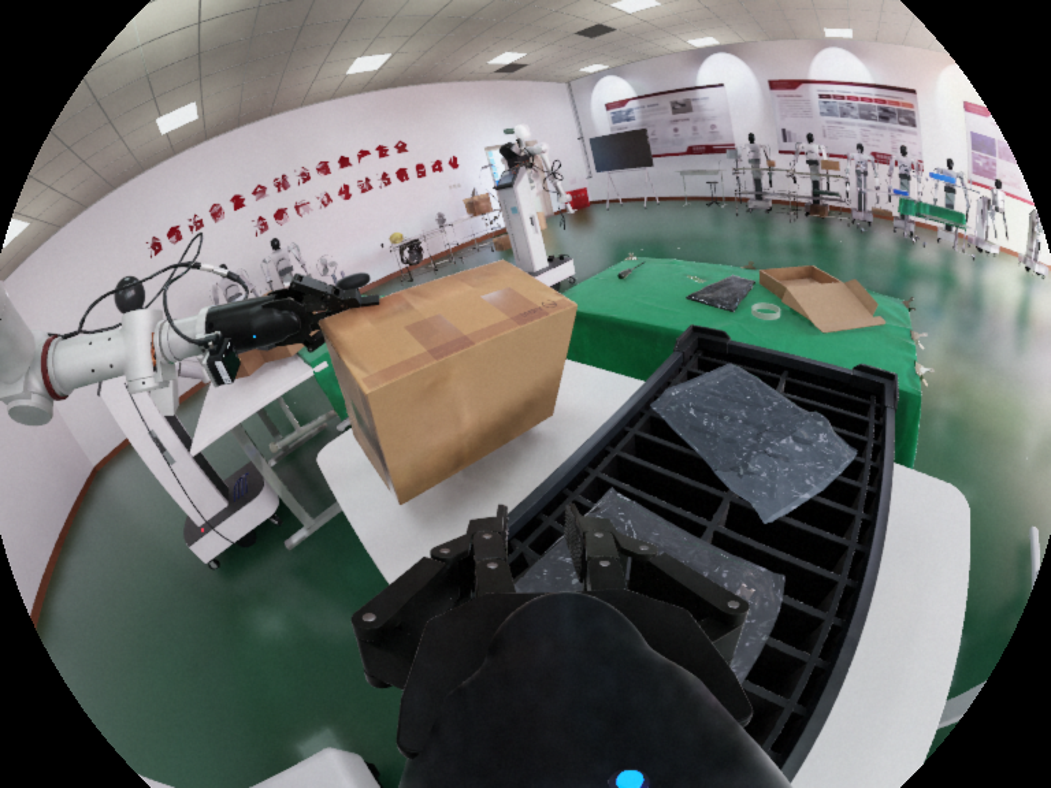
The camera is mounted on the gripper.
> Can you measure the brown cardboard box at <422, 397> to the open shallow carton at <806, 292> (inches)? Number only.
43.0
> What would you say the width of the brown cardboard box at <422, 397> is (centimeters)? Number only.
33.2
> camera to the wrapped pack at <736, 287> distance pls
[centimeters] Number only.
104.4
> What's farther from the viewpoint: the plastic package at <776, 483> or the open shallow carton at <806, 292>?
open shallow carton
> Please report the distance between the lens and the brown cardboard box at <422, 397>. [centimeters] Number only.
40.4
